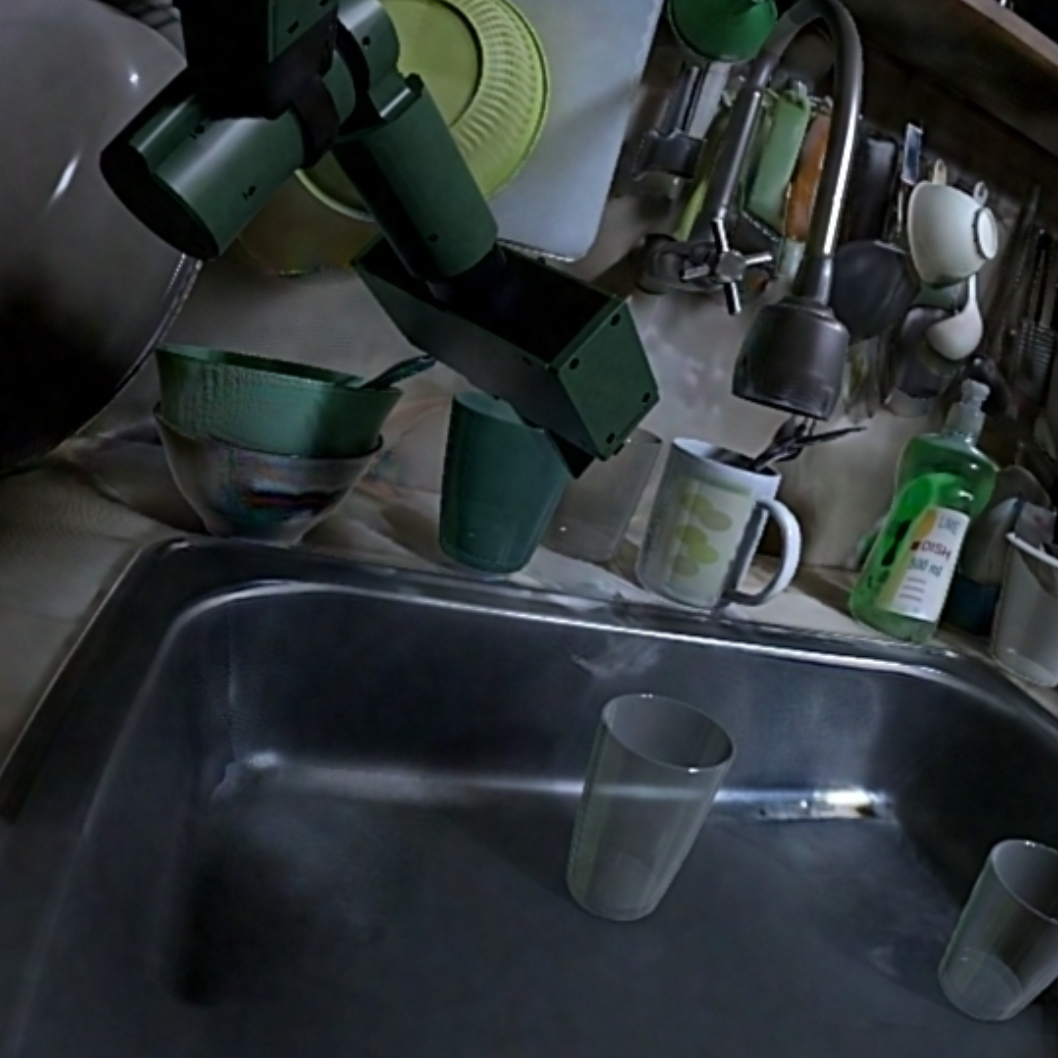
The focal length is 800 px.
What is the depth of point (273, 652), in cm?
41.1
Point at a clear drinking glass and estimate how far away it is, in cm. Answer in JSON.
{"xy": [676, 784], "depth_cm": 36.3}
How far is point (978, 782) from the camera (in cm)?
55.6
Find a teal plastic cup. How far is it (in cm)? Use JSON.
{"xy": [527, 487], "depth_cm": 45.6}
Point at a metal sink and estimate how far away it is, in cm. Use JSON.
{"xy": [216, 876], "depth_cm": 33.5}
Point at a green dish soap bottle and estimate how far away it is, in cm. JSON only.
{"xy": [903, 609], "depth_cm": 60.7}
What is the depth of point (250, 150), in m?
0.19
